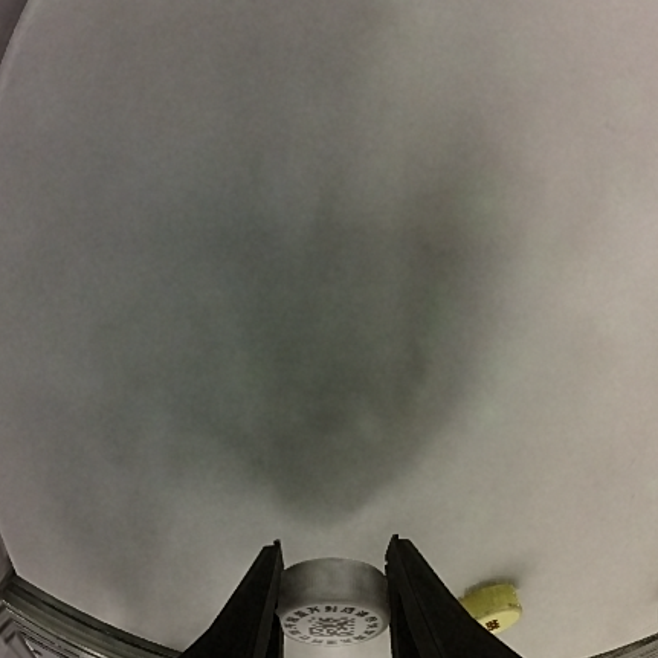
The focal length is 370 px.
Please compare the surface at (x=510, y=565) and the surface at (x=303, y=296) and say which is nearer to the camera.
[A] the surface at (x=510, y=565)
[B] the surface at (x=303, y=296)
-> [B]
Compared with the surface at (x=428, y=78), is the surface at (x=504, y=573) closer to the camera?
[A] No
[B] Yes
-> [A]
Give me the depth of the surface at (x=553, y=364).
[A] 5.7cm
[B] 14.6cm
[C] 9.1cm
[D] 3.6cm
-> [C]
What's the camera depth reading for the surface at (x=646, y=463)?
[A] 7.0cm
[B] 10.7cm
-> [B]
